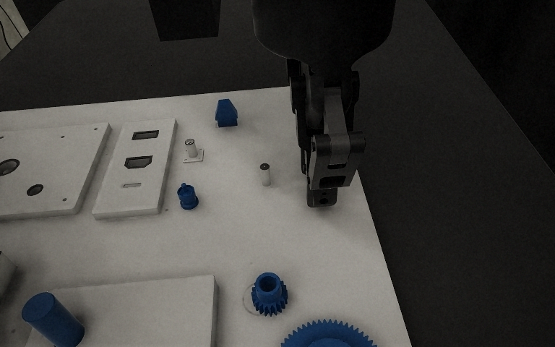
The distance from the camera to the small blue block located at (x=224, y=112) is 357 millimetres.
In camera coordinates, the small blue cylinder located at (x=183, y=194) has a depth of 292 millimetres.
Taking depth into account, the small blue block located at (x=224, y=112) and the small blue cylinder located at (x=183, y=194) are 100 millimetres apart.
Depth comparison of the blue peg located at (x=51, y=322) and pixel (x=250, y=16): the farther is pixel (x=250, y=16).
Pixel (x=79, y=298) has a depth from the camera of 234 millimetres.
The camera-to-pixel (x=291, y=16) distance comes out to 174 millimetres.
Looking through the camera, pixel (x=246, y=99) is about 402 millimetres away.
